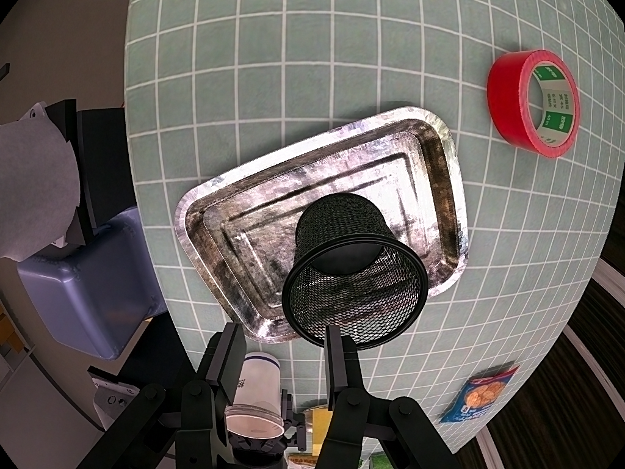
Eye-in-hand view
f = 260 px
- the red tape roll at pixel column 506, row 80 to point column 45, row 137 dist: 0.44 m
- point column 330, row 348 to the black mesh pen holder at pixel column 337, row 221 dist: 0.08 m
- point column 194, row 451 to the paper cup at pixel column 232, row 419 dist: 0.26 m
- point column 149, row 268 to point column 51, row 225 dist: 0.27 m
- point column 408, row 256 to point column 274, row 384 dist: 0.24 m
- shallower of the black mesh pen holder at pixel column 337, row 221 and the paper cup at pixel column 232, row 419: the black mesh pen holder
